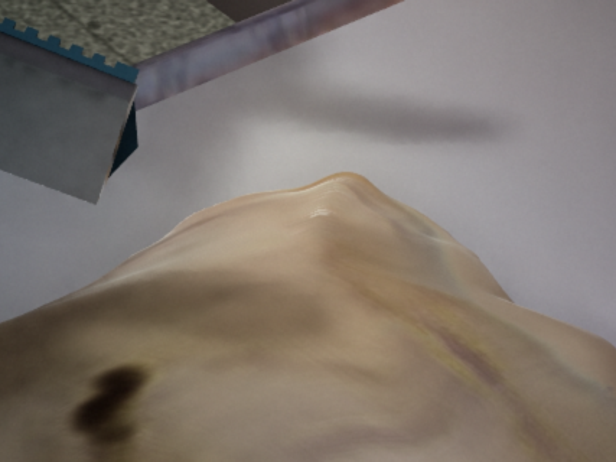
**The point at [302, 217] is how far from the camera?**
~41.0 cm

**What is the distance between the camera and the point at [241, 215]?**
~42.2 cm

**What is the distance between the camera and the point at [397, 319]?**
~38.7 cm

